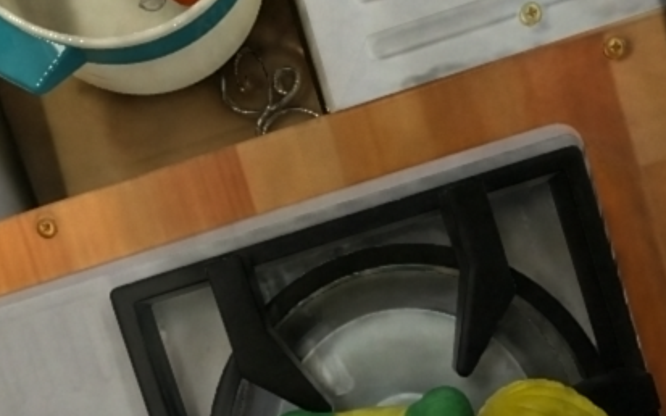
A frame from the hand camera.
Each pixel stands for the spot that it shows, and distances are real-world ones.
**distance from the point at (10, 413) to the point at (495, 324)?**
0.145 metres

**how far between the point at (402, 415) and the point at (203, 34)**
0.179 metres

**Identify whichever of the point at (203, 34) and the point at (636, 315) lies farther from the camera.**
the point at (203, 34)

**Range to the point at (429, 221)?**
0.160 metres

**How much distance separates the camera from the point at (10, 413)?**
0.156 metres

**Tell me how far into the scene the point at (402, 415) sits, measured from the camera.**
0.120 metres

